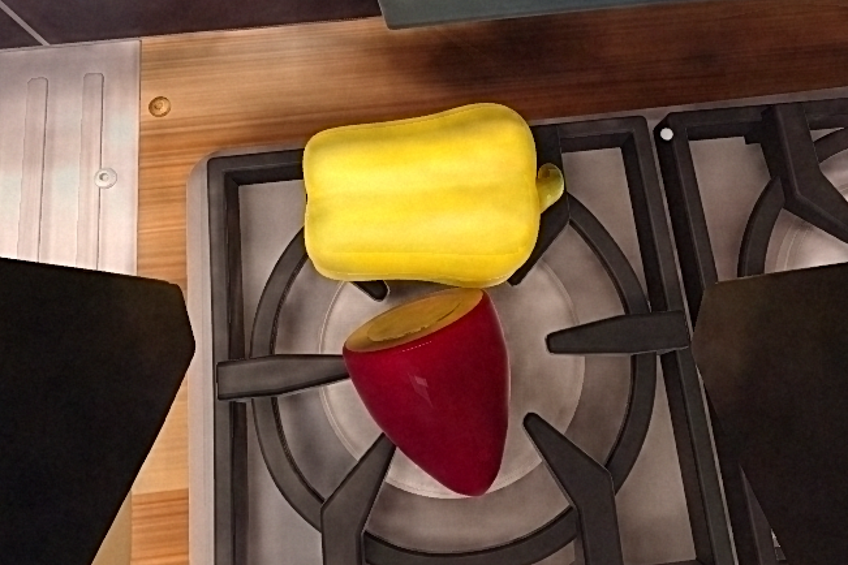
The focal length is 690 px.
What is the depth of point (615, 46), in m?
0.24
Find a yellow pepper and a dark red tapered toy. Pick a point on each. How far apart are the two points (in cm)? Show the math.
Yellow pepper: pixel (482, 190), depth: about 15.5 cm
Dark red tapered toy: pixel (437, 348), depth: about 15.5 cm
Difference across the image: about 3.7 cm
Depth difference = 15.5 - 15.5 = 0.0 cm
Total distance = sqrt(difference across the image^2 + depth difference^2) = sqrt(3.7^2 + 0.0^2) = 3.7 cm
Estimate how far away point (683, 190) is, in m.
0.20
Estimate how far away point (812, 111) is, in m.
0.21
